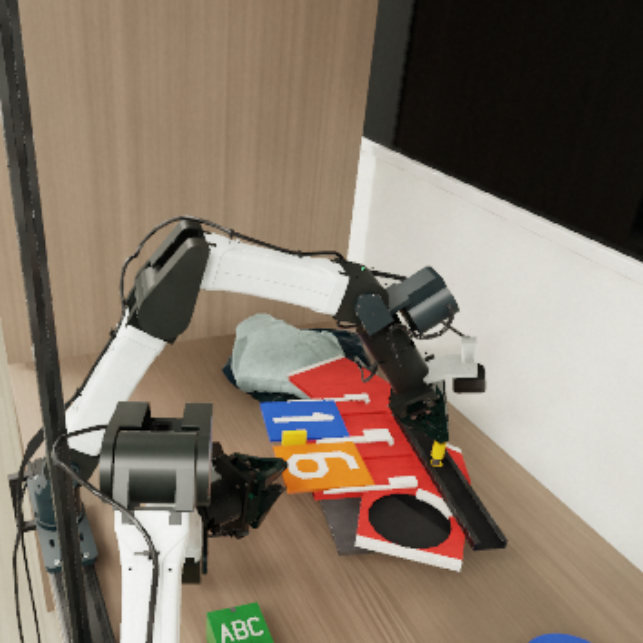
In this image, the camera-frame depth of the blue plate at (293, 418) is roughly 1.1 meters.
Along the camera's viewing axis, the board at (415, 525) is 0.9 meters out.
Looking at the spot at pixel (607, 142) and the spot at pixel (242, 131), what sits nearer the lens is the spot at pixel (607, 142).
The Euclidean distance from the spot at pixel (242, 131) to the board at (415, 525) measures 0.9 meters.
